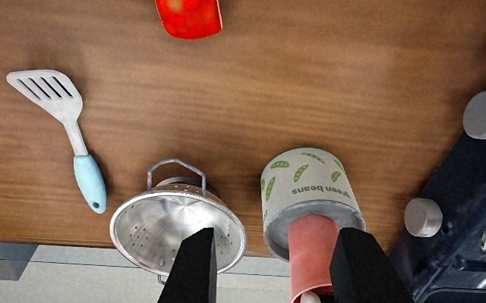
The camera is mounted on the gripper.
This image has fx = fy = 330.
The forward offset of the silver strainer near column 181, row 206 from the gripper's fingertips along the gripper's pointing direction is 0.11 m.
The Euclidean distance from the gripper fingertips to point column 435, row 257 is 0.19 m.
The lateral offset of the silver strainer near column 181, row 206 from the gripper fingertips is 0.06 m left.
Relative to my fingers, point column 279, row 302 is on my right.
